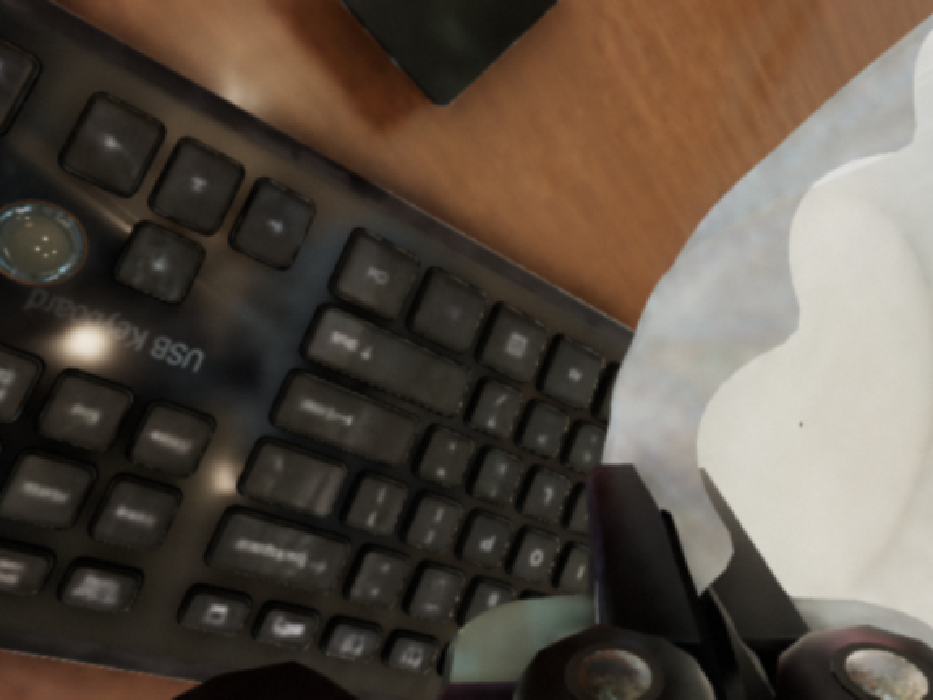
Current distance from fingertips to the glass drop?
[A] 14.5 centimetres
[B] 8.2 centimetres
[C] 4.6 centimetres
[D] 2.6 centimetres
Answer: [A]
